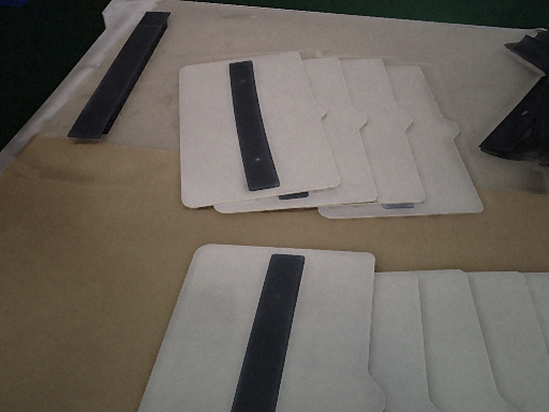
- depth of the white panel near (440, 305): 49 cm.
- the black strip near (130, 55) camera range: 80 cm.
- range the black strip near (130, 55) to the surface at (132, 134): 16 cm.
- the thin panel near (440, 180)/the surface at (187, 290) farther from lens: The thin panel near (440, 180).
- range to the surface at (510, 90): 75 cm.
- distance from the thin panel near (440, 180) to the white panel near (440, 305): 17 cm.
- the surface at (470, 56) or the surface at (132, 134) in front: The surface at (132, 134).
